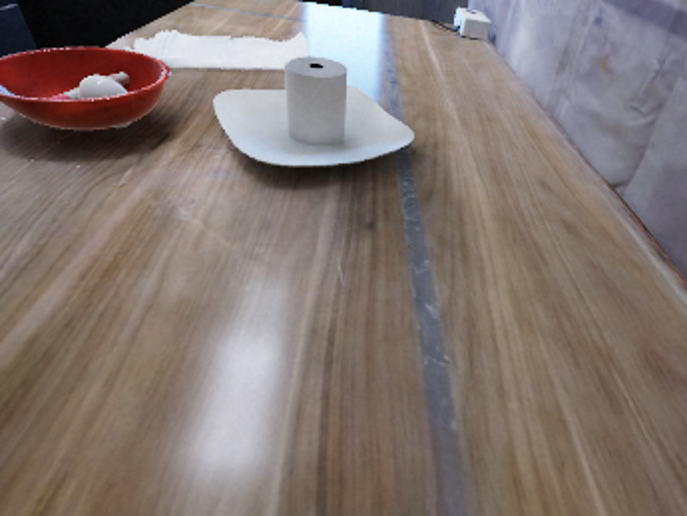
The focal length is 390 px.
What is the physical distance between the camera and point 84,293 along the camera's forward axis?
1.001 feet

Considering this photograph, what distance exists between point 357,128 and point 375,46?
430 mm

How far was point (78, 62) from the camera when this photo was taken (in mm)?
521

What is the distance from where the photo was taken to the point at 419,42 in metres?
0.893

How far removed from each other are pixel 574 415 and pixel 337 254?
0.704 feet

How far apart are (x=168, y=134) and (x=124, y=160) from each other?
0.218ft

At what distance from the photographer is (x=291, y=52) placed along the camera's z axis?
71.3 centimetres

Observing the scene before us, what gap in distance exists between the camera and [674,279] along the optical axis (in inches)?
12.89

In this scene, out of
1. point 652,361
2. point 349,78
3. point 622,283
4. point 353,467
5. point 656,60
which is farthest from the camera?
point 349,78

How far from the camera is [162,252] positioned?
0.338 metres

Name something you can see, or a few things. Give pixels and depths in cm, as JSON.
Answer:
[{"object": "white paper roll", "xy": [313, 96], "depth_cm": 43.4}, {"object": "white cloth", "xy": [186, 48], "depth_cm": 68.9}, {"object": "white dish", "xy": [379, 132], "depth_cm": 50.2}, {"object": "white power strip box", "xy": [464, 18], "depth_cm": 94.4}, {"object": "red bowl", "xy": [18, 88], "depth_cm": 48.1}]

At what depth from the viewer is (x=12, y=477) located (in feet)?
0.722

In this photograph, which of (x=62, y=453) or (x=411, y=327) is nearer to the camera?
(x=62, y=453)

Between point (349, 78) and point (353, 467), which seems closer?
point (353, 467)

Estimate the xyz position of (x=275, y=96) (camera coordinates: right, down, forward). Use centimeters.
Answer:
(-8.7, -22.4, 55.3)

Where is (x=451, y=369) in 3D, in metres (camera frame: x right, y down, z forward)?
(0.075, 0.076, 0.260)

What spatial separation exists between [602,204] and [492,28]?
2.651 feet

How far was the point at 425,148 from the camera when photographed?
0.496 meters
